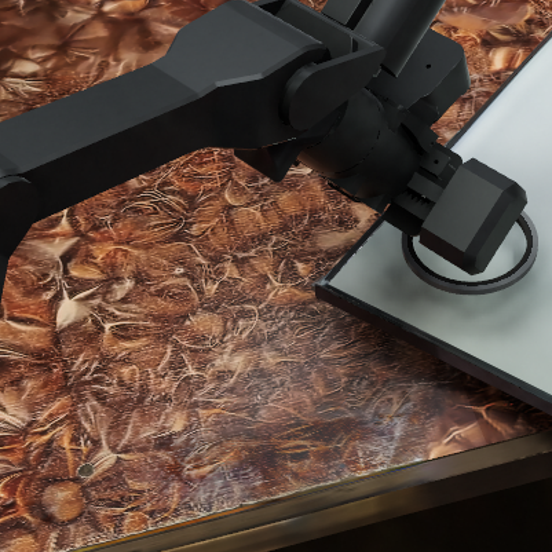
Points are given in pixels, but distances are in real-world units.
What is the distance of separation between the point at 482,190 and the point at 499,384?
13.6 centimetres

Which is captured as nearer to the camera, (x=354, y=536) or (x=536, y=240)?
(x=536, y=240)

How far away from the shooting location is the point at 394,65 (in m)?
0.84

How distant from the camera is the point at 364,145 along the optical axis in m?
0.86

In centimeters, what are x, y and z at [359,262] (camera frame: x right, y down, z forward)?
(5.7, -0.9, 102.7)

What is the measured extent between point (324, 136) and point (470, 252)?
12.4 cm

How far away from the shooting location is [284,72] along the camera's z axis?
2.509 feet

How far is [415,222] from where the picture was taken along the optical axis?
3.098ft

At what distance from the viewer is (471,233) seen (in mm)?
891

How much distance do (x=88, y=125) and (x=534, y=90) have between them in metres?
0.51

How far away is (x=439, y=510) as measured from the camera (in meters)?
1.89

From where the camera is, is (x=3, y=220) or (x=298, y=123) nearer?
(x=3, y=220)

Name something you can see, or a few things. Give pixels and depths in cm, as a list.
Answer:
- dark grey ring (416, 263): 98.4 cm

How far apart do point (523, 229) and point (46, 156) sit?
41.5 cm

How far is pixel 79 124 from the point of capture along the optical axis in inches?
27.96

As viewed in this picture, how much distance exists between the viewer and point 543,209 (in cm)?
104.6

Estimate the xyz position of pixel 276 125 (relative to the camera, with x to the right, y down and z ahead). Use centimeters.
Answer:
(0.0, -7.8, 78.3)
